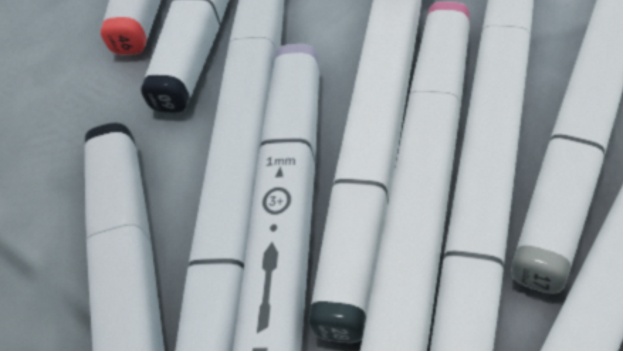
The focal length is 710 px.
<question>For this image, is the camera closer to point (605,252) or not, when compared with point (453,175)?</question>
<answer>yes</answer>
<question>For this image, is the camera closer to point (622,216) or not, when compared with point (314,178)?</question>
<answer>yes</answer>
<question>Find the distance between point (207,240) and the camera. Round it. Reply in plain English.</question>
<answer>The z-distance from the camera to point (207,240) is 18 cm.</answer>
<question>Estimate how far from the lens point (315,218) is. Round it. Reply in plain English.</question>
<answer>The photo places point (315,218) at a depth of 20 cm.</answer>
<question>From where this photo was taken, how far away is point (128,272)? Round it. Reply in plain English.</question>
<answer>The z-distance from the camera to point (128,272) is 18 cm.</answer>
<question>How far do you reckon point (315,218) is from point (453,175)? Round it. Reply in plain English.</question>
<answer>Point (453,175) lies at a distance from point (315,218) of about 4 cm.</answer>
